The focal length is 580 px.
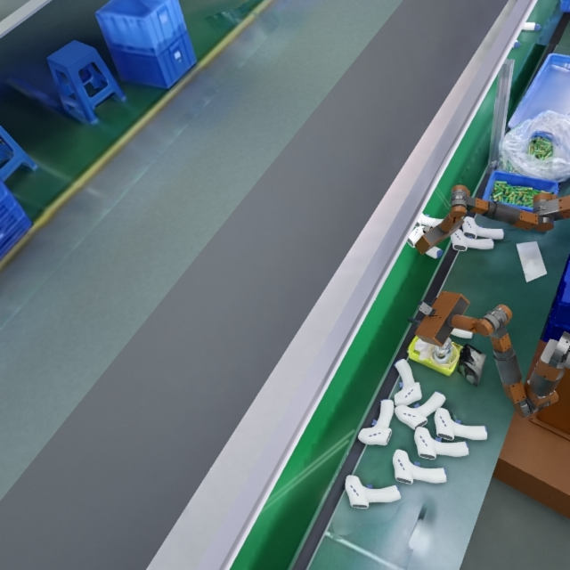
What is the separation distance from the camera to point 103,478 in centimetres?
96.1

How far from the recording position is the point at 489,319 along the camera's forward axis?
152.3 centimetres

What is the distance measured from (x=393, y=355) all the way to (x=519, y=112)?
4.063 ft

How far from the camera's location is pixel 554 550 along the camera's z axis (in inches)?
85.49

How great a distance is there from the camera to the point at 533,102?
8.275ft

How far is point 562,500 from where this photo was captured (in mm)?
2100

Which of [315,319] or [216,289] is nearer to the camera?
[216,289]

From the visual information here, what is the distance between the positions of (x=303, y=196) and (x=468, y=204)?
2.470ft

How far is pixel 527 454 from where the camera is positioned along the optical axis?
215.0cm

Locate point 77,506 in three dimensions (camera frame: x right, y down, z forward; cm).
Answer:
(-33.2, 35.5, 92.4)

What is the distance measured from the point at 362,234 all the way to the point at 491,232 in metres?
0.711

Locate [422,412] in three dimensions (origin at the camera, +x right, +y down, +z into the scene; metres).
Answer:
(0.415, 0.386, 1.742)

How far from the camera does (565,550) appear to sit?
216.5 cm

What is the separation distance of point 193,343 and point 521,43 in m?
2.604

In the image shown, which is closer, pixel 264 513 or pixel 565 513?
pixel 264 513

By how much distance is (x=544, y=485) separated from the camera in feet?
6.899

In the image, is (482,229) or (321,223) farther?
(482,229)
